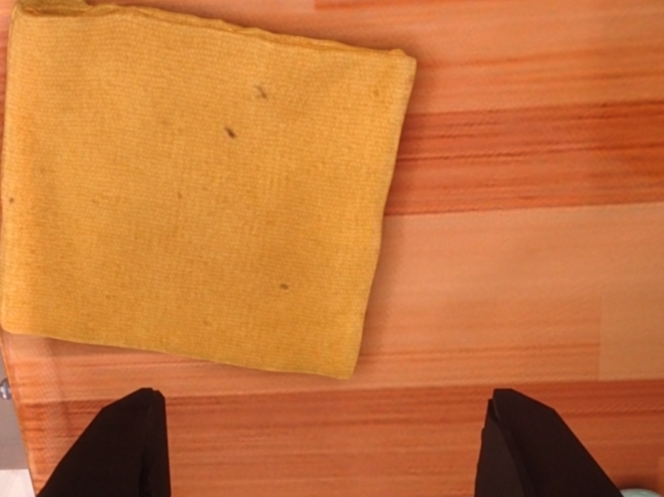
- tool-frame move to the yellow cloth at (x=132, y=172): left by 46 millimeters, up by 14 millimeters, forward by 92 millimeters
- the point at (x=597, y=134) vertical alignment error from the gripper axis, hand camera: up by 24 millimeters
- forward distance from the jaw tips along the tool axis to the point at (x=209, y=279): 92 millimeters
- the point at (x=597, y=134) side-to-side offset from the fingertips: right by 76 millimeters
- hand lateral shift for the point at (x=209, y=279): left by 27 millimeters
